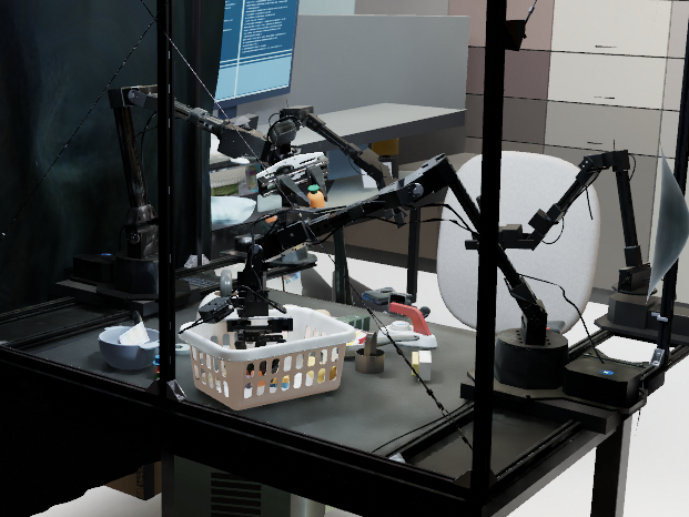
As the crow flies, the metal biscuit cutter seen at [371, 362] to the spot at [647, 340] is 0.64 m.
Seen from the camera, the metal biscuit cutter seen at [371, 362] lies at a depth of 2.12 m.
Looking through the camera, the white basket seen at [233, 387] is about 1.90 m away.
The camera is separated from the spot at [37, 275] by 2.51 m.
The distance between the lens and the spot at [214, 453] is 1.90 m.
